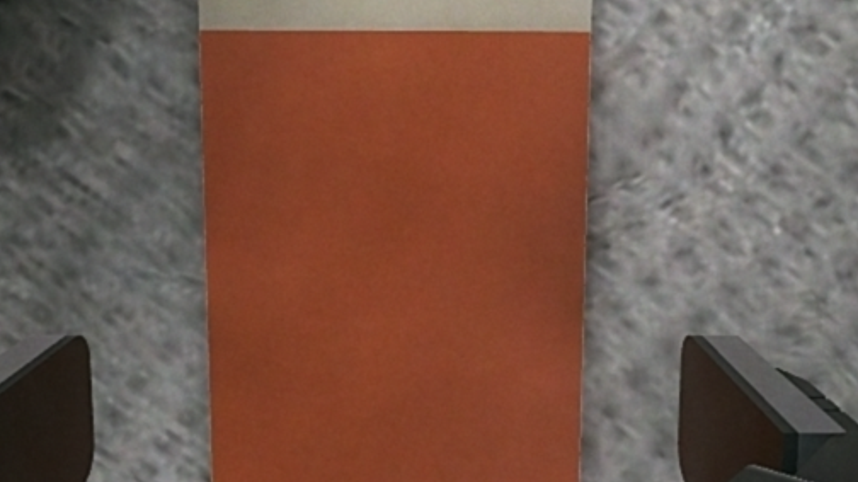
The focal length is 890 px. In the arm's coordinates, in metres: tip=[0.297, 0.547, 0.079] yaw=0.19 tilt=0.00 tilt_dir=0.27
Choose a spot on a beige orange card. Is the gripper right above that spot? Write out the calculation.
Beige orange card: at (343, 55)
Where the gripper would land: (394, 338)
Error right in the image ≈ -0.009 m
Error up in the image ≈ 0.050 m
Image right, in the arm's axes = (cos(yaw), sin(yaw)) = (cos(0.19), sin(0.19)) = (0.982, 0.189)
Image up, in the arm's axes = (-sin(yaw), cos(yaw)) = (-0.189, 0.982)
Move = error right * image right + error up * image up = -0.009 * (0.982, 0.189) + 0.050 * (-0.189, 0.982) = (-0.018, 0.047) m
Target = tip + move = (0.297, 0.547) + (-0.018, 0.047) = (0.279, 0.594) m
Length of the move = sqrt((-0.018)^2 + 0.047^2) = 0.050 m
Lined up (within 0.02 m)? 0.050 >= 0.02, so no
